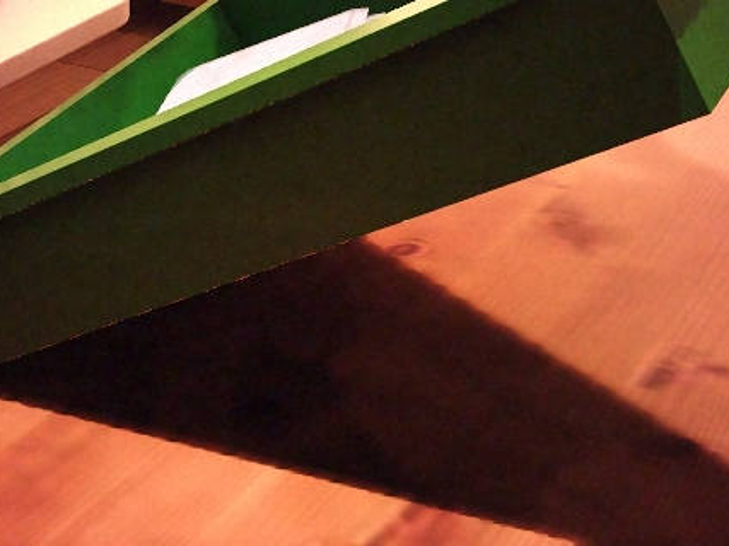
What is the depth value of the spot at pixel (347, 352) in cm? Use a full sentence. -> The camera is separated from the spot at pixel (347, 352) by 73.0 cm.
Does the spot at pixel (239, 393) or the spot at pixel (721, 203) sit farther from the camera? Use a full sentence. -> Comparing how far the spot at pixel (239, 393) and the spot at pixel (721, 203) are from the camera, the farther is the spot at pixel (721, 203).
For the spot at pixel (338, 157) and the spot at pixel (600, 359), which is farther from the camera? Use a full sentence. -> Between the spot at pixel (338, 157) and the spot at pixel (600, 359), the greater distance from the camera belongs to the spot at pixel (600, 359).
